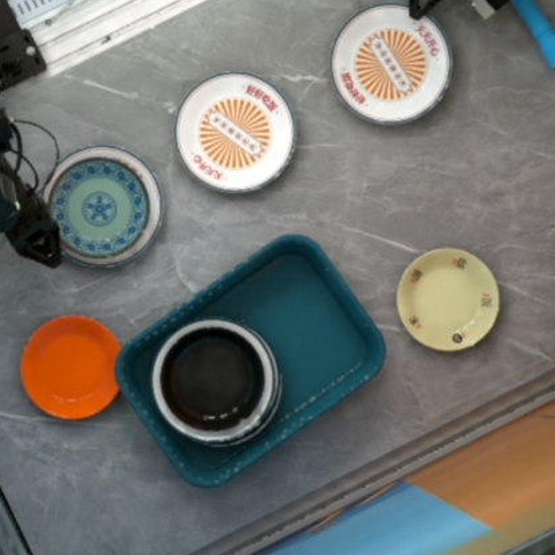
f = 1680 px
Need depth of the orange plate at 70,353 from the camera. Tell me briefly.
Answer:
241 centimetres or so.
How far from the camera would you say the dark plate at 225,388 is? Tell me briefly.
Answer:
239 centimetres or so.
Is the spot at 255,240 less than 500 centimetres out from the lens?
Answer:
yes
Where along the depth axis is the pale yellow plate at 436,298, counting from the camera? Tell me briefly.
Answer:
244 centimetres.
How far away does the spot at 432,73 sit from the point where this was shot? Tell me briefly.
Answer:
Close to 244 centimetres.
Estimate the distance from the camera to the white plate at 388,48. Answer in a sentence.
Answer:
It's 245 centimetres away.
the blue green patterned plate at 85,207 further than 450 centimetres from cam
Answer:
no
